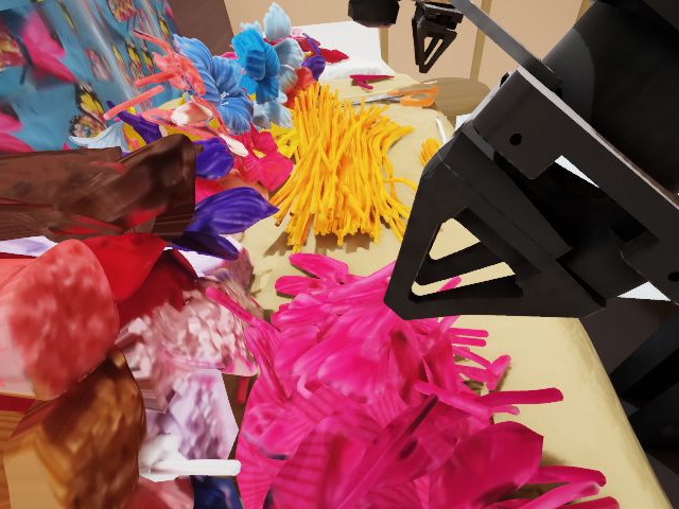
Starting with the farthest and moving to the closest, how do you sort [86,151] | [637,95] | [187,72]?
[187,72]
[86,151]
[637,95]

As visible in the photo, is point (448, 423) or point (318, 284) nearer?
point (448, 423)

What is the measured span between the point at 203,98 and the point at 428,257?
32.2 centimetres

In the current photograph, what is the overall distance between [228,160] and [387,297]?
18.6 centimetres

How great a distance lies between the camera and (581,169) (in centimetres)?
6.9

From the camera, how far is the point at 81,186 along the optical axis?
0.19m

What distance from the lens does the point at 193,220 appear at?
26.0 cm

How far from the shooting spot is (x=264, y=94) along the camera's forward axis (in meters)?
0.46

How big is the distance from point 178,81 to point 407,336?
1.269 ft

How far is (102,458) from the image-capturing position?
0.13m

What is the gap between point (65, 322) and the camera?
4.92 inches

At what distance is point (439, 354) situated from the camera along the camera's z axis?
0.676ft

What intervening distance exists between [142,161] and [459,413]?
0.724ft

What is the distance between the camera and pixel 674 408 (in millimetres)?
560

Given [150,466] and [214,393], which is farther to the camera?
[214,393]

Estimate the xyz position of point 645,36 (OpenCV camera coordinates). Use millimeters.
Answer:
(69, -49, 74)

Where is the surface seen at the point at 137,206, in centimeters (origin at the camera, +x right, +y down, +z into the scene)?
(-10.7, -2.5, 17.7)
